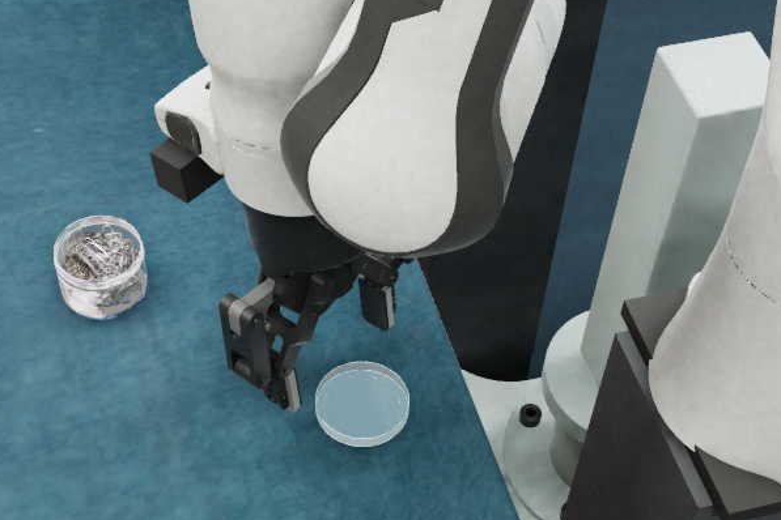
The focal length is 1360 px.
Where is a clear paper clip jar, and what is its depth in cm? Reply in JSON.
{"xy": [94, 298], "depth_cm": 88.9}
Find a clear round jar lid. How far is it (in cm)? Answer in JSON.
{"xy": [353, 390], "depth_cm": 87.8}
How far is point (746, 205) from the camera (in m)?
0.734
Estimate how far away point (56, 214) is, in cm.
96.2
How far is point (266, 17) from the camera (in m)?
0.620
